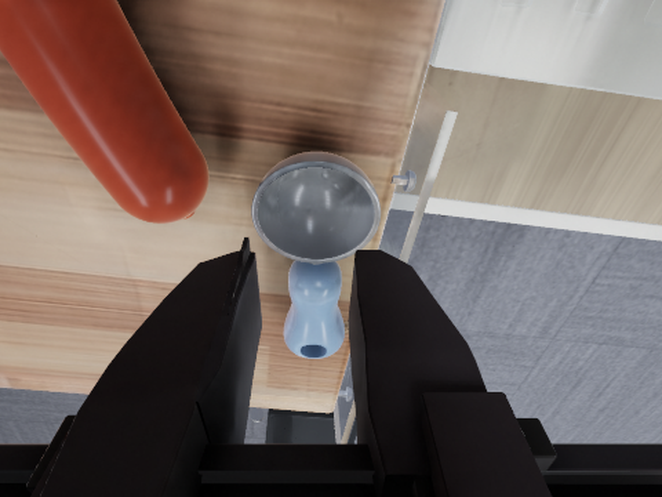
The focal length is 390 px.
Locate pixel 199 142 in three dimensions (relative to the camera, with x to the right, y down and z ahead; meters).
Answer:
(-0.040, -0.032, 0.116)

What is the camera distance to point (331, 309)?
13.1cm

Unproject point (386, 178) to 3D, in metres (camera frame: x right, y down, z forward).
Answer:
(0.018, -0.022, 0.124)

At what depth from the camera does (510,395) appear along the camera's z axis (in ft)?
3.962

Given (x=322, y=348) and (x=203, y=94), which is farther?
(x=322, y=348)

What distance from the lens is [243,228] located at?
0.134 meters

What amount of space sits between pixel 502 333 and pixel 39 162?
1.107 metres

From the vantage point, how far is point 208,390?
0.049 meters

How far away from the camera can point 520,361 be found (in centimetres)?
111.3

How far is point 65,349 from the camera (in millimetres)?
168

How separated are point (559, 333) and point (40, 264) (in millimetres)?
1178

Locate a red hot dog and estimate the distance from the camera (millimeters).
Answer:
[131, 159], 90 millimeters

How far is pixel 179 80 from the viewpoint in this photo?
0.346 feet

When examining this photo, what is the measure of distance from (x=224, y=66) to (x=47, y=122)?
56 mm

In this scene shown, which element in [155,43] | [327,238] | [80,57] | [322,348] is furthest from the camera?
[322,348]

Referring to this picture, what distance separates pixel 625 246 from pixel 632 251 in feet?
0.089

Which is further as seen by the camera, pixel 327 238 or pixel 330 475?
pixel 327 238

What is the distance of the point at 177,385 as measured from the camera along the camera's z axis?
0.157 ft
